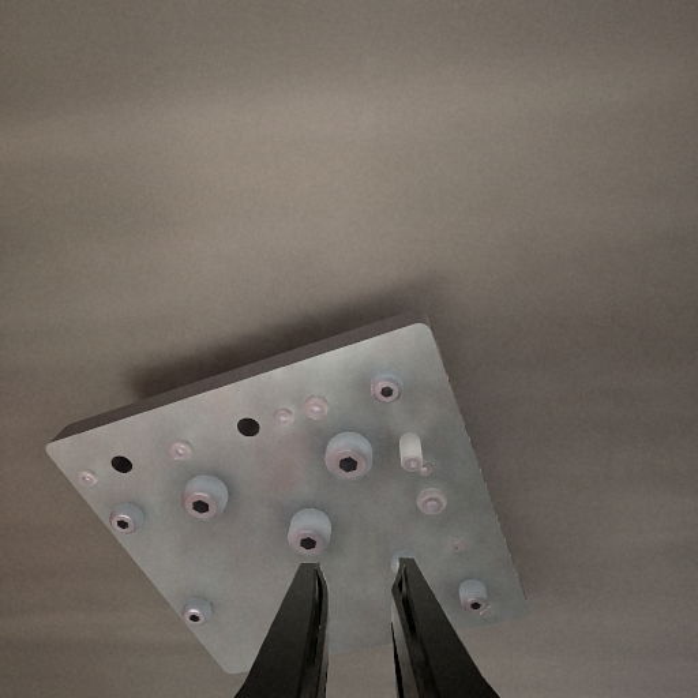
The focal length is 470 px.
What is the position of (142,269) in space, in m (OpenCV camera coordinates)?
(-0.066, -0.025, 0.151)

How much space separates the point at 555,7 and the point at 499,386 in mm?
107

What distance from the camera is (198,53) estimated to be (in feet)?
0.41

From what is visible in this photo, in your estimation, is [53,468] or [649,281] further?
[53,468]

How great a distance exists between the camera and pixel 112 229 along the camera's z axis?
5.74 inches

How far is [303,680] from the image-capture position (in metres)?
0.07

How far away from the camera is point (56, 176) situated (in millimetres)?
140

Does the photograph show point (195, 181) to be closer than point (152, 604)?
Yes

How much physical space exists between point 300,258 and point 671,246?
0.11m

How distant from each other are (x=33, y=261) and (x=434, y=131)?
0.426 ft

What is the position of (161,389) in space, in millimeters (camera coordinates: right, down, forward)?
(-67, 14, 170)

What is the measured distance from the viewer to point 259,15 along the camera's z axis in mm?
120

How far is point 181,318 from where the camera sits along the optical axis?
15.8 centimetres

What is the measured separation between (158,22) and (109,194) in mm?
48

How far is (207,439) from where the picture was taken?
130 mm

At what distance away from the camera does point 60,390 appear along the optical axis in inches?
6.80

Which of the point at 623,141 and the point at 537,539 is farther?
the point at 537,539
